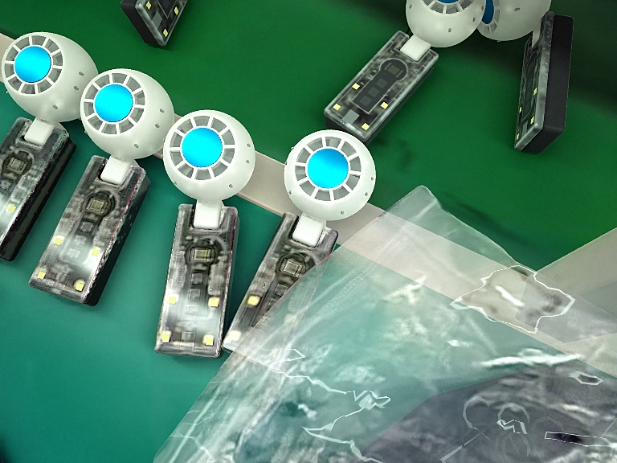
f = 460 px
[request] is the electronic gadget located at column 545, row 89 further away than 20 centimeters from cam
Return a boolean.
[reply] True
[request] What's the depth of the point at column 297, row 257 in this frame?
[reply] 32.1 centimeters
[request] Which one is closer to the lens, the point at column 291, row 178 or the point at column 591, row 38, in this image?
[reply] The point at column 291, row 178
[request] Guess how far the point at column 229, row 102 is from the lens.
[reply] 40.2 centimeters
